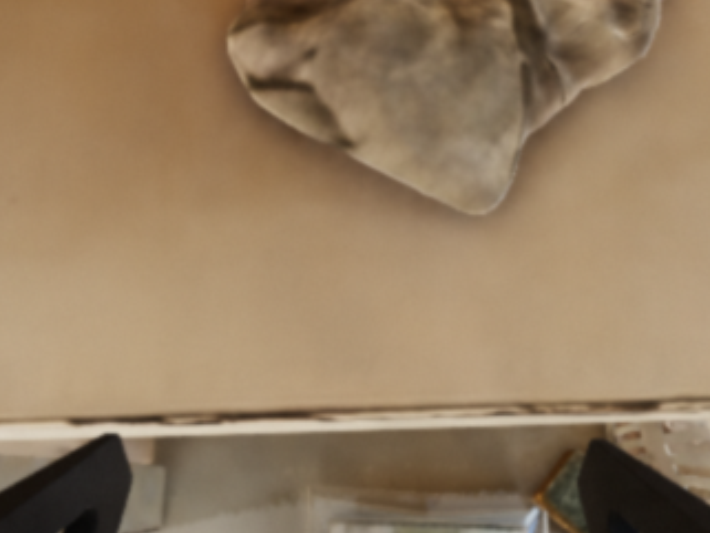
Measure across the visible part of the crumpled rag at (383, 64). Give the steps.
Physical size ≈ 15.2 cm
Edge pixels: (235, 64), (629, 64)
Apparent size = 629 - 235 = 394 px
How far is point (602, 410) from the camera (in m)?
0.180
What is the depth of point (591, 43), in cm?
19.3
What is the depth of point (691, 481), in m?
0.370
